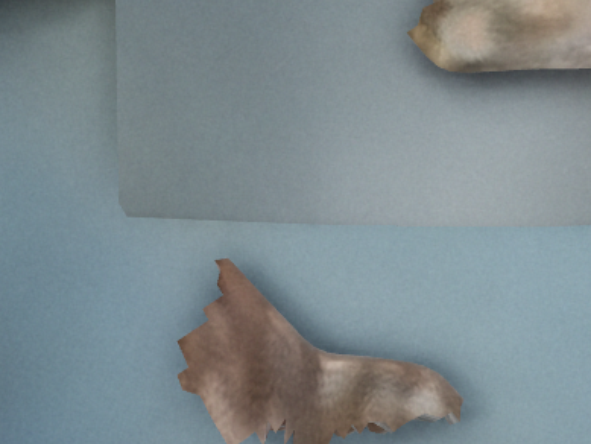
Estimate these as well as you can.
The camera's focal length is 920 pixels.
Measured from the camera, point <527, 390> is 8.3 inches away.
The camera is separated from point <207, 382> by 7.1 inches.
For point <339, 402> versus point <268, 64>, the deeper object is point <268, 64>.
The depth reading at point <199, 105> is 8.7 inches.
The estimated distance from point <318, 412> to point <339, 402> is 0.3 inches.
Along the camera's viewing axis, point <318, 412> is 7.3 inches out.
